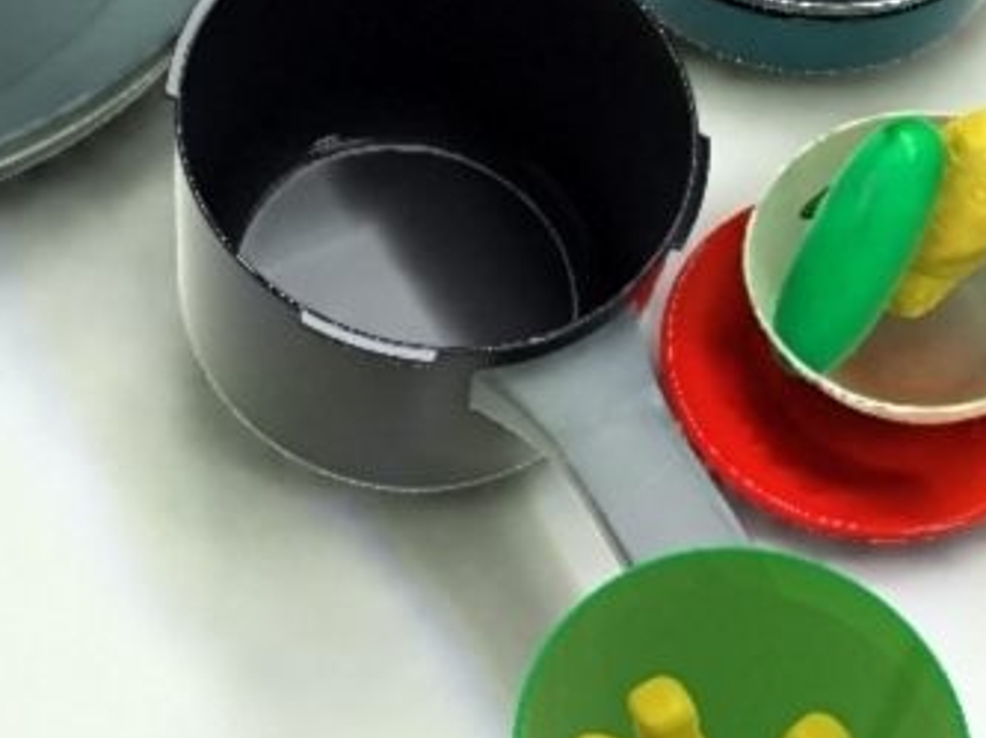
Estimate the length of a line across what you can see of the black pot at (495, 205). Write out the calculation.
Actual size ≈ 11.3 cm
Edges: (178, 249), (704, 192)
Size in pixels = sqrt((704 - 178)^2 + (249 - 192)^2) = 529 px
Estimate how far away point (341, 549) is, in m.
0.601
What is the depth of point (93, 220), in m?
0.657
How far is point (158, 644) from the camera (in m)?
0.585
